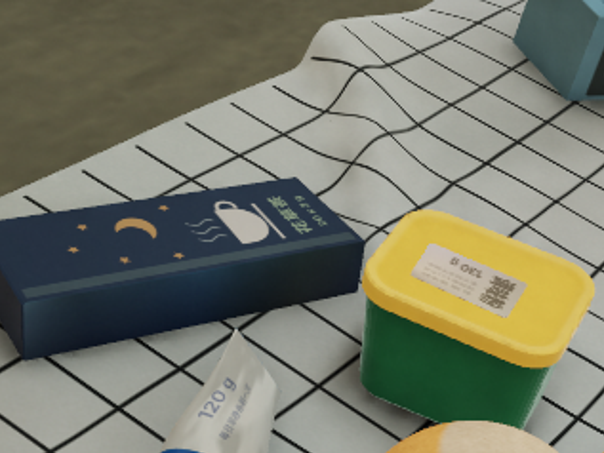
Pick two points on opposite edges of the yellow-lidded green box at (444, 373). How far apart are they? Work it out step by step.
Physical size ≈ 7.9 cm
Endpoints: (362, 345), (537, 406)
Apparent size = √((537 − 362)² + (406 − 345)²) = 185 px
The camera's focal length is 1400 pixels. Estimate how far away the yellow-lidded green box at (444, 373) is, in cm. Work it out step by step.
Distance = focal length × physical size / apparent size = 1400 × 7.9 / 185 = 59.8 cm
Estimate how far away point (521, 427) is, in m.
0.606
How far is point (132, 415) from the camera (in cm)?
57.2
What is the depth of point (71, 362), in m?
0.588
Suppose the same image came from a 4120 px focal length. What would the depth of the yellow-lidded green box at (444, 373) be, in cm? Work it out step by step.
Distance = focal length × physical size / apparent size = 4120 × 7.9 / 185 = 175.9 cm
